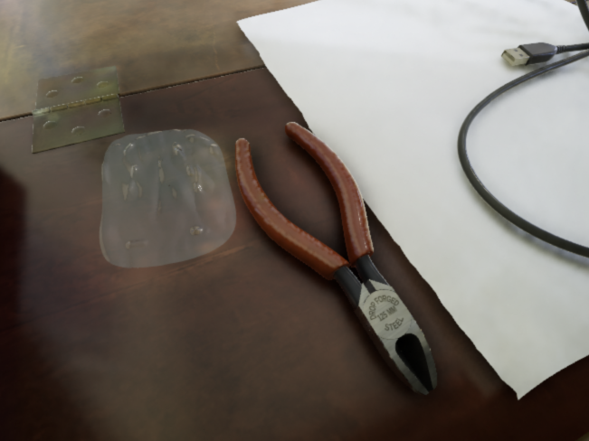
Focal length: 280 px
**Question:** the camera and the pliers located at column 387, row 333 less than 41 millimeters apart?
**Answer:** No

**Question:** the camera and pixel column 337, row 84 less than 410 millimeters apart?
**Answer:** Yes

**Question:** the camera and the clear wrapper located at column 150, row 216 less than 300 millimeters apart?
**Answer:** Yes

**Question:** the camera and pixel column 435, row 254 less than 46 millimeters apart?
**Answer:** No

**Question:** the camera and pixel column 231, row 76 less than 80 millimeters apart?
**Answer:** No

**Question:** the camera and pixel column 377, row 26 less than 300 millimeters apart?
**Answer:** Yes

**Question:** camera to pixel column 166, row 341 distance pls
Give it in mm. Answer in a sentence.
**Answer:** Pixel column 166, row 341 has a depth from the camera of 103 millimeters.

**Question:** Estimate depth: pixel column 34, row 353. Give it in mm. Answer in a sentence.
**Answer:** Pixel column 34, row 353 lies at roughly 101 millimeters from the camera.

